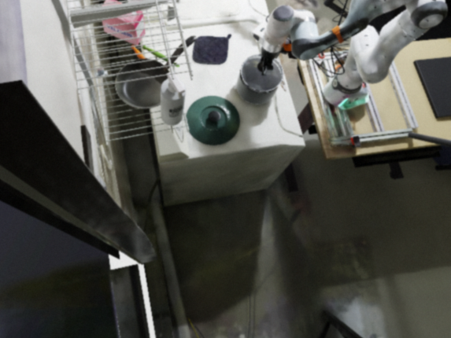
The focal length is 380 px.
Measured side to side, is the black pot holder larger than 0.3 meters?
A: Yes
B: No
B
